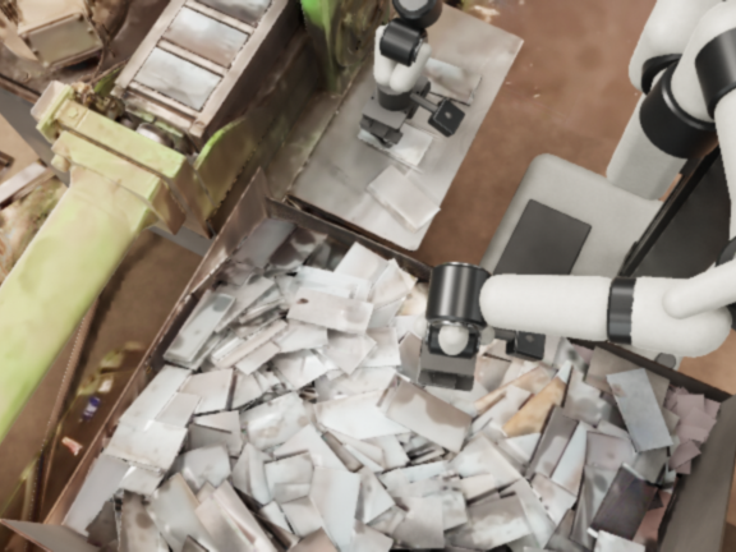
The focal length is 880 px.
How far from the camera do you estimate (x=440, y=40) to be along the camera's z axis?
60.30 inches

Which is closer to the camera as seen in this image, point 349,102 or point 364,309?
point 364,309

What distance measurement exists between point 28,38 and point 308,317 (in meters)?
0.662

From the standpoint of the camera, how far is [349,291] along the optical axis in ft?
4.267

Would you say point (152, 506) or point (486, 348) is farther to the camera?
point (486, 348)

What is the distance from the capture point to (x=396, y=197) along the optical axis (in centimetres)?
143.8

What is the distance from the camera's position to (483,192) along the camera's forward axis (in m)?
2.189

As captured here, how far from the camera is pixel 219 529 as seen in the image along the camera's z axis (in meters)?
1.089

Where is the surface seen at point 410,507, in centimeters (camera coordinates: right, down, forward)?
(5.6, 30.2, 114.6)

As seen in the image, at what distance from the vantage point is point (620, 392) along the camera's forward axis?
1246 millimetres

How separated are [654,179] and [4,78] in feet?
3.718

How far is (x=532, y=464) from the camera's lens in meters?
1.207

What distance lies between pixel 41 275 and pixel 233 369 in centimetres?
28.2

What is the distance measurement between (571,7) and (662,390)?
1.402 m

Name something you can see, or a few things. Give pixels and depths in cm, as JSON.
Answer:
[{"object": "loose metal plate", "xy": [414, 410], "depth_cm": 123.3}, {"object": "flat metal plate", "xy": [594, 401], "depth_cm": 124.5}]

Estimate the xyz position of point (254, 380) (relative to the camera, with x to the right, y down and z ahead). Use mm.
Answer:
(-155, 142, 1203)

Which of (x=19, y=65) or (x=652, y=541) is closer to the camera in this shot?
(x=652, y=541)

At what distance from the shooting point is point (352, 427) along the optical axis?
1220 millimetres
